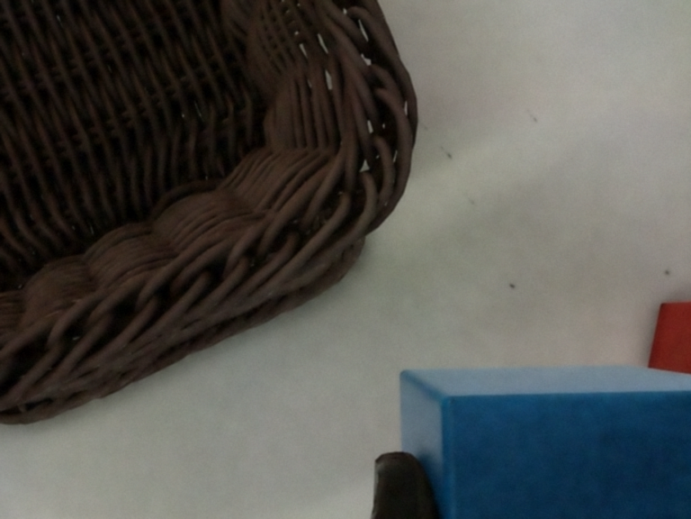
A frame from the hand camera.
Input: Depth estimate for the spot at pixel <609, 417>, please.
Output: About 9.2 cm
Input: Depth estimate for the spot at pixel <242, 352>, please.
Output: About 29.7 cm
Input: Depth estimate for the spot at pixel <206, 71>, please.
Output: About 21.9 cm
Input: Depth estimate for the spot at pixel <132, 461>, please.
Output: About 29.1 cm
Input: Depth estimate for the spot at pixel <494, 80>, please.
Output: About 31.3 cm
